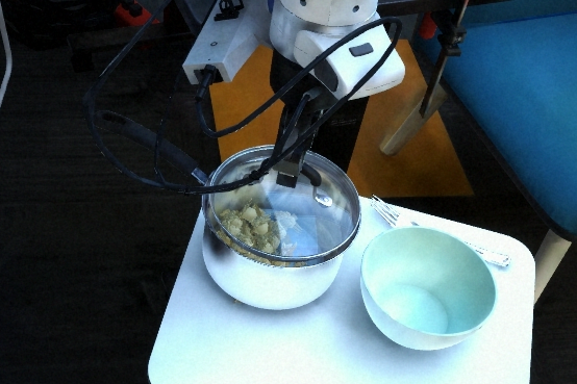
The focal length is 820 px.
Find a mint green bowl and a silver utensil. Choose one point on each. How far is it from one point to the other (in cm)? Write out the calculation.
Mint green bowl: at (398, 270), depth ≈ 96.2 cm
Silver utensil: at (399, 223), depth ≈ 103.6 cm
Offset in the image plane ≈ 5.6 cm
Depth offset = 103.6 − 96.2 = 7.4 cm
Straight-line distance = √(offset in the image plane² + depth offset²) = √(5.6² + 7.4²) = 9.3 cm
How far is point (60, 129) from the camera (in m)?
1.965
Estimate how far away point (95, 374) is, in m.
1.545
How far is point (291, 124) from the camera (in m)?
0.689
